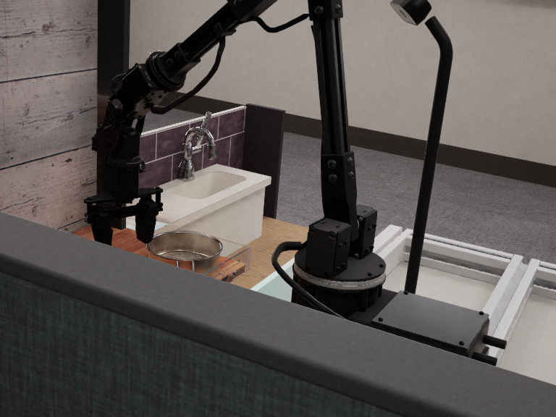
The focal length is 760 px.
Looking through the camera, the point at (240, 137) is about 1.532 metres away.
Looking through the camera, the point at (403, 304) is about 0.770 metres away.
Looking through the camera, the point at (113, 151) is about 0.888 metres away.
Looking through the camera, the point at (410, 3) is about 0.788 metres away.
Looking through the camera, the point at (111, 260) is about 0.483 metres away.
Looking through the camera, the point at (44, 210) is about 1.024 metres away.
